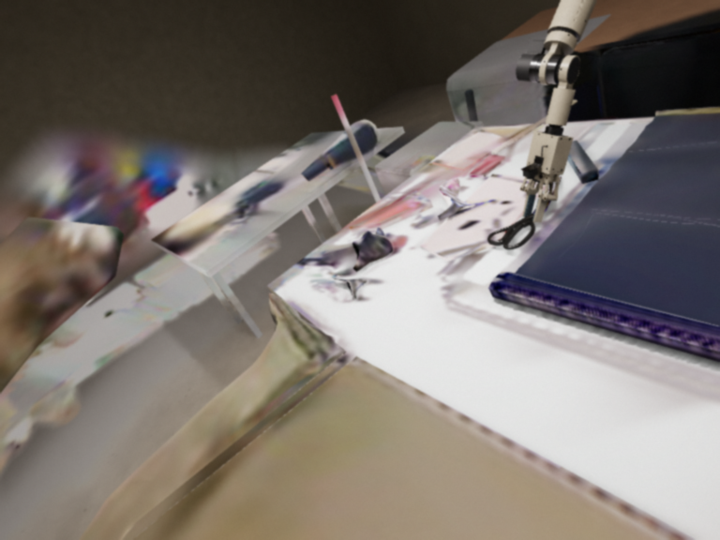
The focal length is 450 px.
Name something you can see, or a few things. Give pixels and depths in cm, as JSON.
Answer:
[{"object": "dark small bag", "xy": [370, 252], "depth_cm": 122.4}, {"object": "black handled scissors", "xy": [517, 226], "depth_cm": 107.9}, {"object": "pale pink sheet", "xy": [457, 241], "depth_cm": 113.7}]

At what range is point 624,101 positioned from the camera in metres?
2.04

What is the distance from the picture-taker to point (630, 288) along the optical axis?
30.89 inches

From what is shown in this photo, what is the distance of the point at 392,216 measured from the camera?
1.36 meters

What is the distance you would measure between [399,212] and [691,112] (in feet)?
2.55

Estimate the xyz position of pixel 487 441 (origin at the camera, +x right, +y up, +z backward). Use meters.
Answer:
(0.191, -0.255, -0.675)

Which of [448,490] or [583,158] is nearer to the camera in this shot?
[448,490]

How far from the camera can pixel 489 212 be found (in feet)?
3.88

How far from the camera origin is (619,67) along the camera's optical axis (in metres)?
1.98

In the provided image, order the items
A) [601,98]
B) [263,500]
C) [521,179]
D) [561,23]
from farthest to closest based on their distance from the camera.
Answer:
[601,98] → [521,179] → [561,23] → [263,500]

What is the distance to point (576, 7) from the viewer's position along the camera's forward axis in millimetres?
928

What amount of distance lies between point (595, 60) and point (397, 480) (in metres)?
2.16

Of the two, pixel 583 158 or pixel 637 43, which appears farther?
pixel 637 43

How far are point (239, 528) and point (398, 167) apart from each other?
1644mm

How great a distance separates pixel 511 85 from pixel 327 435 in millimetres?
2088

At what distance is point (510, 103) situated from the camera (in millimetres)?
2353

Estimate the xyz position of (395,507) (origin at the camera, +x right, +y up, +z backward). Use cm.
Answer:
(5.0, -34.1, -65.1)

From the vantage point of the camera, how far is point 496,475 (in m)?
0.63
